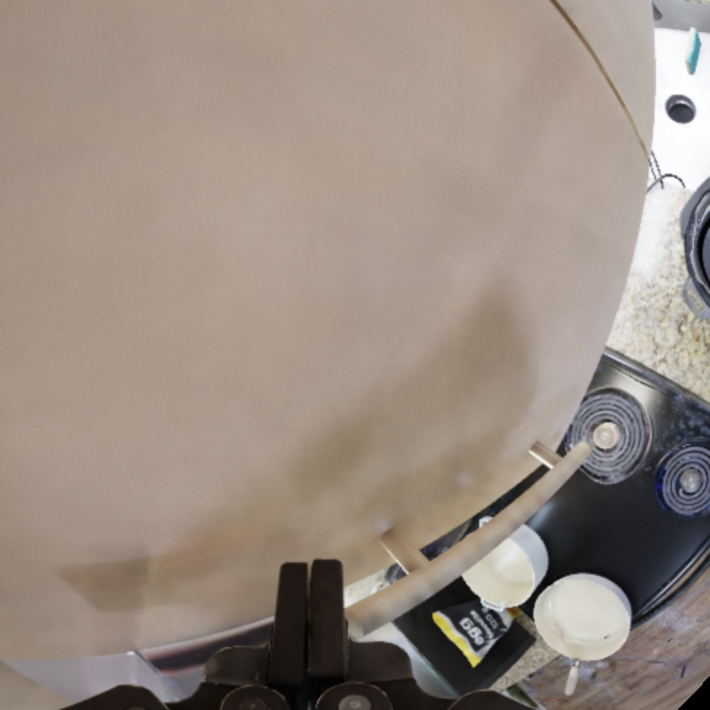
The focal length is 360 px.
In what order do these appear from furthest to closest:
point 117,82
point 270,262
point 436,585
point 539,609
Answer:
point 539,609 > point 436,585 > point 270,262 > point 117,82

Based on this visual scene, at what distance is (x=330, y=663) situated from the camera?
4.8cm

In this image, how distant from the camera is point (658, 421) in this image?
0.554 meters

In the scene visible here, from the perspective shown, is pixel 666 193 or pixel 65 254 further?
pixel 666 193

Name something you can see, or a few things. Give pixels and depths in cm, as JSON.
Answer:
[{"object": "white frying pan", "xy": [601, 609], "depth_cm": 60.5}]

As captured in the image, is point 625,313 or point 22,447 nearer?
point 22,447

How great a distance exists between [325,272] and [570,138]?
10.8cm

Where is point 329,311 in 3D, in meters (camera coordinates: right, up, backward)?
(-0.005, 0.008, -0.068)

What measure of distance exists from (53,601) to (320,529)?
0.288 feet

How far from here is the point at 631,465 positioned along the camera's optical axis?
61.2cm

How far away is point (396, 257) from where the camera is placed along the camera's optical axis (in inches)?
2.82

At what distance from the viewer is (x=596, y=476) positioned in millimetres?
680

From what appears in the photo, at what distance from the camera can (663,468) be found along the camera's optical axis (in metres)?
0.546

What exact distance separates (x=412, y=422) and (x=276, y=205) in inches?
2.89

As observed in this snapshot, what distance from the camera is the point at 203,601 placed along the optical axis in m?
0.092

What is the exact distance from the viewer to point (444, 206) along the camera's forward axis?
0.073 m

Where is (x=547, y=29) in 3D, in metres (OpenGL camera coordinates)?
(0.064, 0.099, -0.067)

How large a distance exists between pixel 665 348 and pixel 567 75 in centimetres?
77.9
